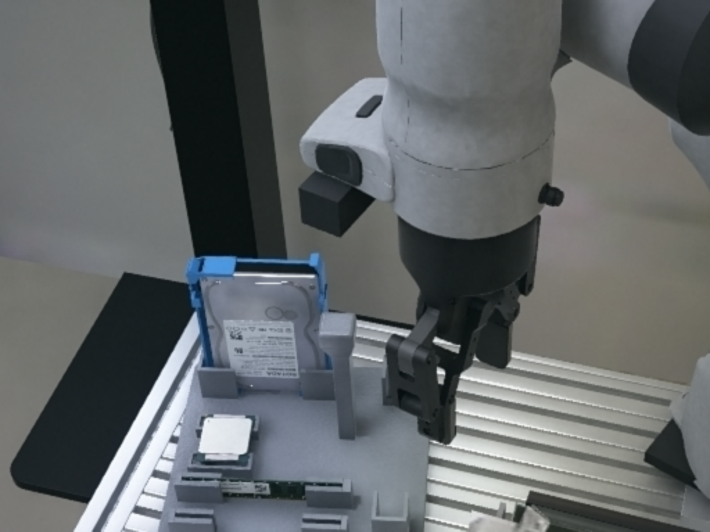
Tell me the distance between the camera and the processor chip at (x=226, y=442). 1.23 metres.
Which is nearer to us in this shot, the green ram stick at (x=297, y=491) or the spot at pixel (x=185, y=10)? The green ram stick at (x=297, y=491).
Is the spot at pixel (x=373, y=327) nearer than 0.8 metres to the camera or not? No.
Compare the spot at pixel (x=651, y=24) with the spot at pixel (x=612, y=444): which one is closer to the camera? The spot at pixel (x=651, y=24).
